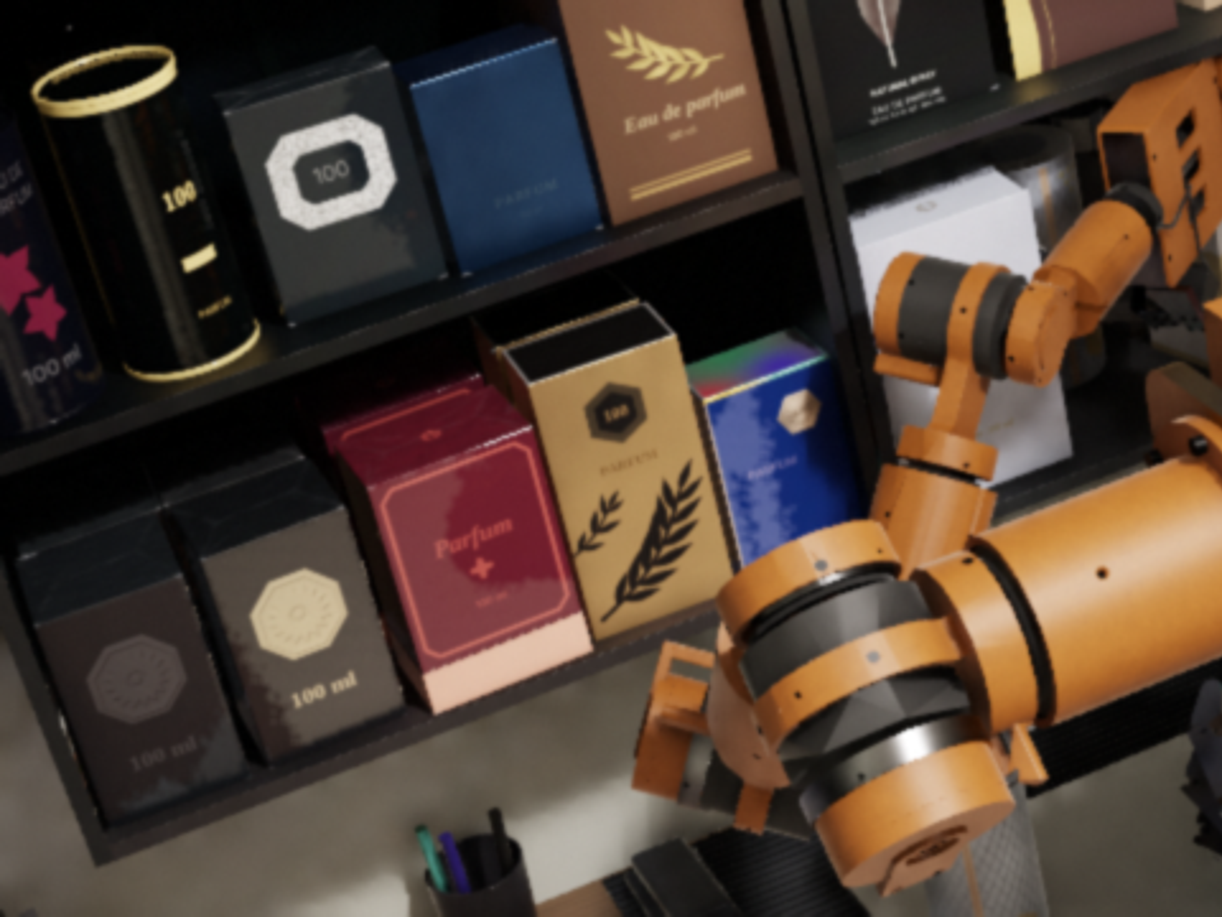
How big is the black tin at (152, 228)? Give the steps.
Physical span: about 19.8 cm
Opposite edges: (95, 54), (201, 374)
Apparent span = sqrt((201 - 95)^2 + (374 - 54)^2) = 337 px
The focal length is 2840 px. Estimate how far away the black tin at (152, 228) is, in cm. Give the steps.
Distance from the camera = focal length * physical span / apparent span = 2840 * 19.8 / 337 = 166.9 cm
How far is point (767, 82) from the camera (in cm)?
177.9
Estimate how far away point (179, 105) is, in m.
1.65
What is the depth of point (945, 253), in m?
1.88
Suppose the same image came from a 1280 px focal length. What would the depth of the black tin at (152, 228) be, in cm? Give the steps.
Distance from the camera = focal length * physical span / apparent span = 1280 * 19.8 / 337 = 75.2 cm
